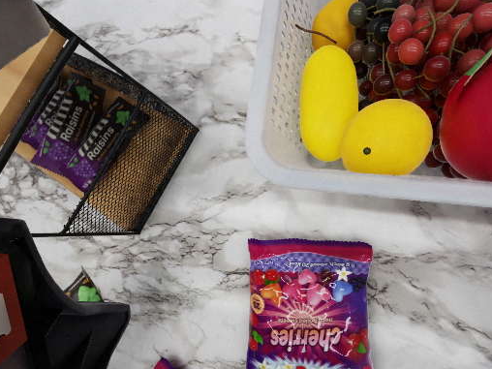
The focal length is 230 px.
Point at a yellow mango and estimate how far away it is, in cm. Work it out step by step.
Position in the image: (322, 115)
Opposite edges: (329, 45), (329, 161)
Span in the image = 161 - 45 = 116 px
Physical span ≈ 11.1 cm
Distance = focal length × physical span / span in the image = 230 × 11.1 / 116 = 22.0 cm
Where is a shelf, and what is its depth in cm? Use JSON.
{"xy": [21, 81], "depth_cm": 15.1}
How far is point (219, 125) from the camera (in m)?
0.311
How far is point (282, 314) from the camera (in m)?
0.235
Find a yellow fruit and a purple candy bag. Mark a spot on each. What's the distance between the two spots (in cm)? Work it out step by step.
Yellow fruit: at (374, 150), depth ≈ 17.1 cm
Purple candy bag: at (311, 343), depth ≈ 22.1 cm
Offset in the image plane ≈ 18.0 cm
Depth offset = 22.1 - 17.1 = 5.0 cm
Distance = √(offset in the image plane² + depth offset²) = √(18.0² + 5.0²) = 18.7 cm
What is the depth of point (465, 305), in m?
0.228
